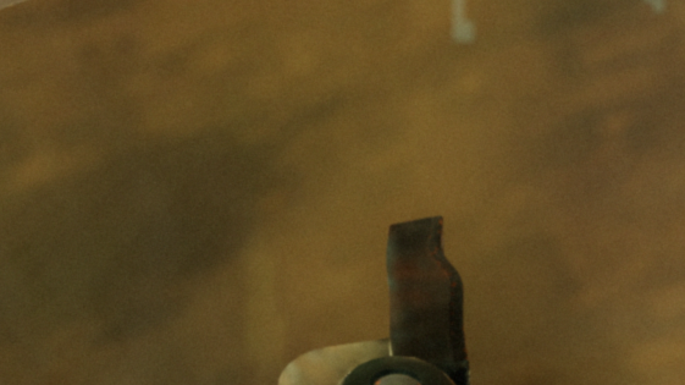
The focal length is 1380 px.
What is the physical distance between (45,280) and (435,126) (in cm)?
7.6

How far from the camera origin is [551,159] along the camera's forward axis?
0.239m

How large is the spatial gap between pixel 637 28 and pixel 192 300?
92mm

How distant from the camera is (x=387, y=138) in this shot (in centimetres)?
24.6

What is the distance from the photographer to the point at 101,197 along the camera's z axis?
10.07 inches

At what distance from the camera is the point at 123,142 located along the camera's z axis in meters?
0.258

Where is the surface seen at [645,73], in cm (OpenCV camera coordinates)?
(5.3, -2.1, 23.9)

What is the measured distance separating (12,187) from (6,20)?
33mm

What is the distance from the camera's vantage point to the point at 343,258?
0.243m

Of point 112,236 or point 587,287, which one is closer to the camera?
point 587,287

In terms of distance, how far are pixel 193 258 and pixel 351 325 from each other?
0.032 m

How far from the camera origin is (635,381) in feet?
0.742

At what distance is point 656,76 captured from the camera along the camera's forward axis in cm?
23.8

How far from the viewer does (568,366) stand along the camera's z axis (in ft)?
0.752

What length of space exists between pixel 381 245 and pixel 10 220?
0.070 m

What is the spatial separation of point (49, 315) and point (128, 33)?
0.180 ft

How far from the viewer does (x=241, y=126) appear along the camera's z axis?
253 millimetres

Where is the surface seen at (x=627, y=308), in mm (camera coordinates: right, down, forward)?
(48, 20, 230)

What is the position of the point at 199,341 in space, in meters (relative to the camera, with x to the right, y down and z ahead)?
(-0.025, 0.026, 0.245)
